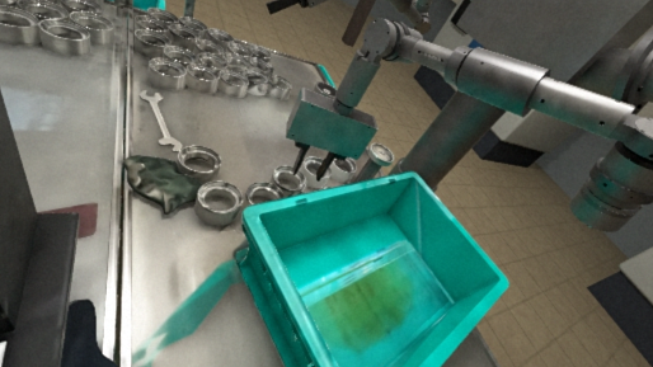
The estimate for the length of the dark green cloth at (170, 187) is 12.5 cm.
